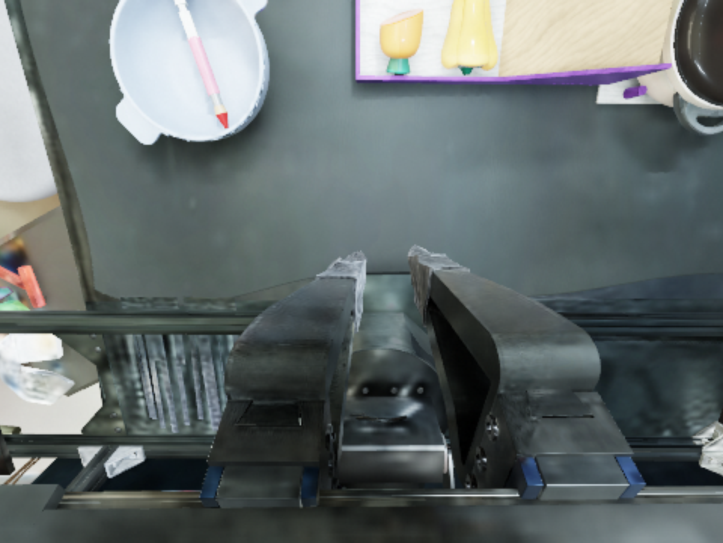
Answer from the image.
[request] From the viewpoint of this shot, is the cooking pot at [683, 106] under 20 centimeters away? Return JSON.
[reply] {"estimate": false}
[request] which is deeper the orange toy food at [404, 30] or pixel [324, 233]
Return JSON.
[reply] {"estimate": "pixel [324, 233]"}
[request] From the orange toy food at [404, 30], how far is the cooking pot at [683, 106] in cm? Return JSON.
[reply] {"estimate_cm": 23.6}
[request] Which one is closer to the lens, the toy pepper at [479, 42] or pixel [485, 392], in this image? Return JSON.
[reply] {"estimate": "pixel [485, 392]"}
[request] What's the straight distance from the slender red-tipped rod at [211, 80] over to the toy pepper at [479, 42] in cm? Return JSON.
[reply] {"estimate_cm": 22.6}
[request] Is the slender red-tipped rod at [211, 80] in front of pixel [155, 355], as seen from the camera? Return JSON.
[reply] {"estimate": true}
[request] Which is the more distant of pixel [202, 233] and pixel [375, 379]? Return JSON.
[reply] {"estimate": "pixel [202, 233]"}
